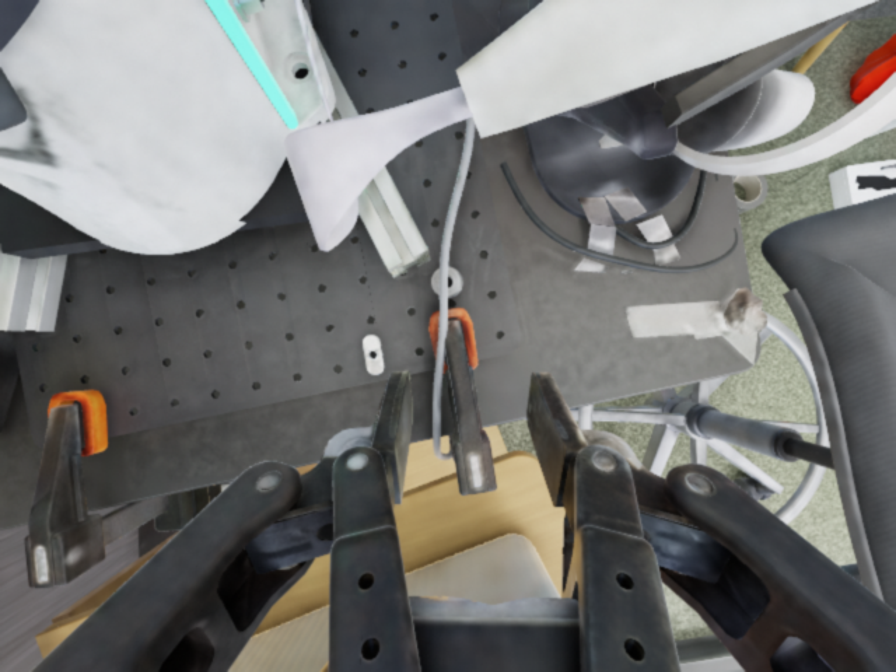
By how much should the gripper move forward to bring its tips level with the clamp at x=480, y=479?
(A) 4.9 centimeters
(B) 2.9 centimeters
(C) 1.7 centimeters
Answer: (B)
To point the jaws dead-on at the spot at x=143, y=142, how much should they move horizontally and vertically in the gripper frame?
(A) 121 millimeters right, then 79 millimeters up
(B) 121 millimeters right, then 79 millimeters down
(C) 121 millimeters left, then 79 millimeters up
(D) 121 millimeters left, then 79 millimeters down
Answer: (C)
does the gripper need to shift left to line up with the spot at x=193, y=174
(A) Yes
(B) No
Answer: (A)
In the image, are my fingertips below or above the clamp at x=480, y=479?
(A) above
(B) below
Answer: (A)
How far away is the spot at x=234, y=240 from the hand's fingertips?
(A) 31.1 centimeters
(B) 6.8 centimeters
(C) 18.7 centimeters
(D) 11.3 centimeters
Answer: (C)
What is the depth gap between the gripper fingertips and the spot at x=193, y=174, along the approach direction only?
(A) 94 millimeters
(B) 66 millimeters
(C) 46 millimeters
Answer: (B)
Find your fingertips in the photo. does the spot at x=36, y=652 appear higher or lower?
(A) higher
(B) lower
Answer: (B)
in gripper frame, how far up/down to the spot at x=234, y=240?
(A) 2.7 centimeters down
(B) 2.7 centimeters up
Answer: (B)
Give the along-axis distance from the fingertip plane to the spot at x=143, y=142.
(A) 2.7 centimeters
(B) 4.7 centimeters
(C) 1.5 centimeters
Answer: (B)
